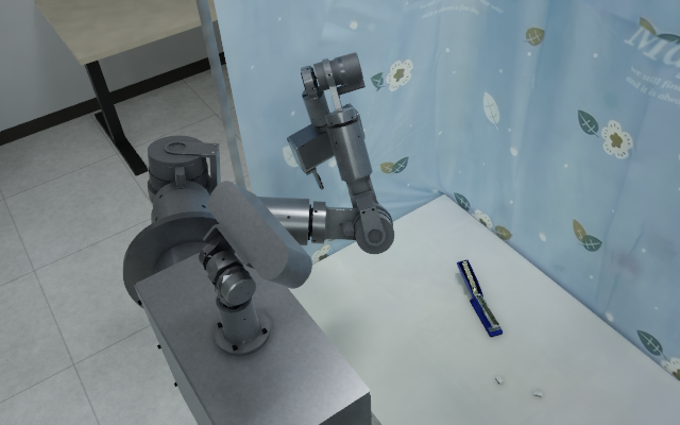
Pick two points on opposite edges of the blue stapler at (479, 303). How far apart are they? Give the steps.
Actual span ≈ 22.4 cm
Edge pixels: (459, 261), (495, 335)
Span in pixels = √((495 - 459)² + (335 - 261)²) = 82 px
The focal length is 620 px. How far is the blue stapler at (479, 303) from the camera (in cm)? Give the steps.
Depth = focal length × actual span / span in pixels = 620 × 22.4 / 82 = 169.4 cm
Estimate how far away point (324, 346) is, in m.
0.767
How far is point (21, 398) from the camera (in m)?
2.323
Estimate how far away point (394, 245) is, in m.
1.786
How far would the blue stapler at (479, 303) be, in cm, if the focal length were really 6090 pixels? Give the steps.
Depth = focal length × actual span / span in pixels = 6090 × 22.4 / 82 = 1663.6 cm
